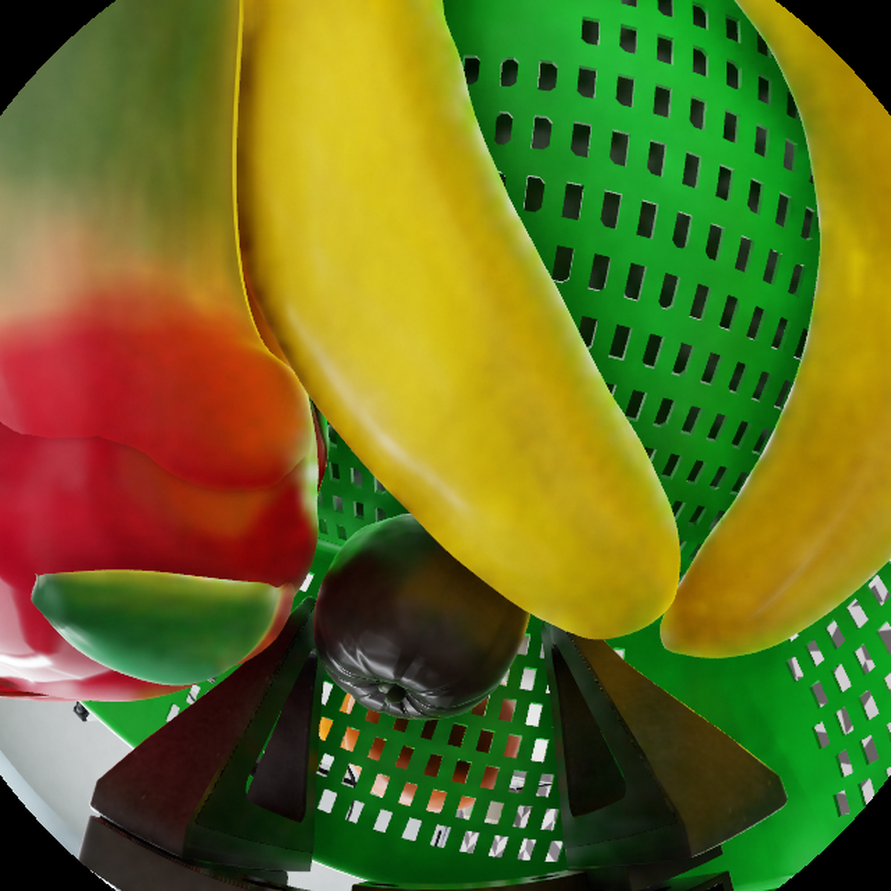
- Does the spot at pixel [589, 82] lie on the left-hand or right-hand side of the gripper?
- right
- Is moving up or moving down in the wrist cam view what aims the gripper at the spot at pixel [589, 82]?
- up
- How much more must the gripper move forward for its fingers to be level with the spot at pixel [589, 82]?
- around 0.7 centimeters
